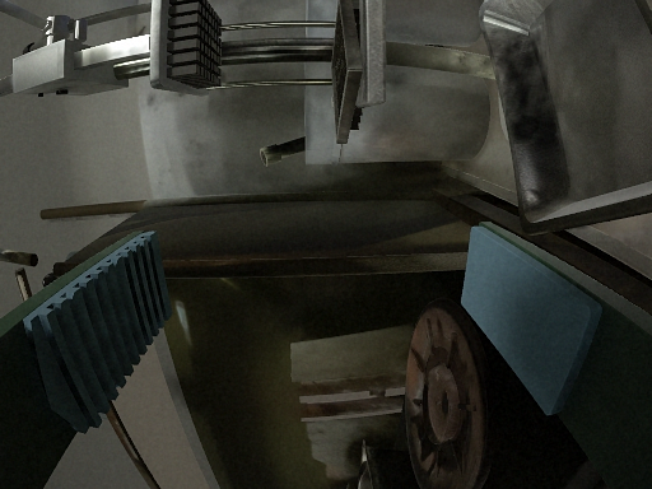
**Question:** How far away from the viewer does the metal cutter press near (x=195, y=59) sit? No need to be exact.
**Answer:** ~8 in.

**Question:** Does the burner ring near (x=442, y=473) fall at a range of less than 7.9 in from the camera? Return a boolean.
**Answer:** False

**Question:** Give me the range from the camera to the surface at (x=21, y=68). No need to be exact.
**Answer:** ~7 in.

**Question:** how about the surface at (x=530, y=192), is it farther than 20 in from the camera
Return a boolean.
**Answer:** False

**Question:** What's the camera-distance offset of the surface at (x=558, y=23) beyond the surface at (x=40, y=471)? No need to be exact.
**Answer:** ~7 in.

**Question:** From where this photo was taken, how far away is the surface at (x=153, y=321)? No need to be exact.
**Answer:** ~3 in.

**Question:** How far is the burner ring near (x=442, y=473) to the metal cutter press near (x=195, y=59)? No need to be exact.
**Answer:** ~20 in.

